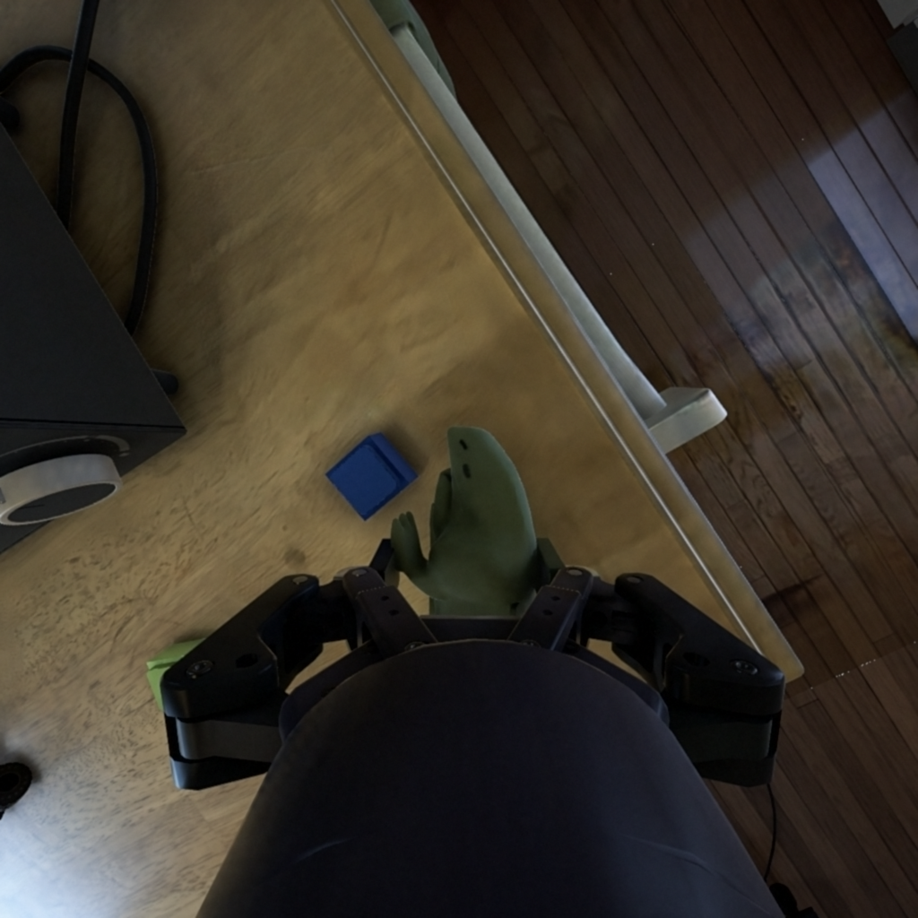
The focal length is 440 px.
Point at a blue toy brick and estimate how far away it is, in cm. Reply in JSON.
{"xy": [361, 484], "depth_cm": 22.0}
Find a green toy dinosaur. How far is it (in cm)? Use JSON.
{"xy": [492, 515], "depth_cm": 17.6}
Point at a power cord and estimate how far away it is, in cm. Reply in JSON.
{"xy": [64, 179], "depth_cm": 23.7}
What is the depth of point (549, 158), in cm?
102.9
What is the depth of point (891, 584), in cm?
105.8
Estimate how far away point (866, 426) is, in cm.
101.6
